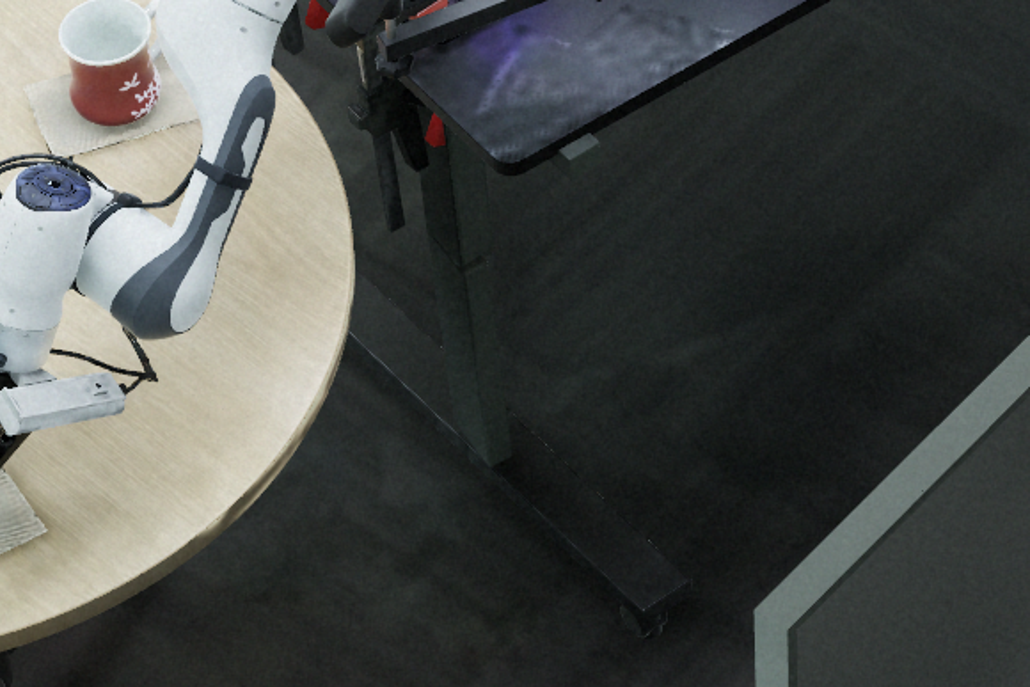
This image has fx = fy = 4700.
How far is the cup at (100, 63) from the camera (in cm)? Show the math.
Physical size ≈ 8.3 cm
Edges: (69, 63), (152, 63)
Size in the image = 152 - 69 = 83 px
Distance from the camera = focal length * physical size / size in the image = 4700 * 8.3 / 83 = 470.0 cm
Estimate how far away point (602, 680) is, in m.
5.113
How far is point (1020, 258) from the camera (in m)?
5.440
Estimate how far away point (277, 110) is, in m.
4.692
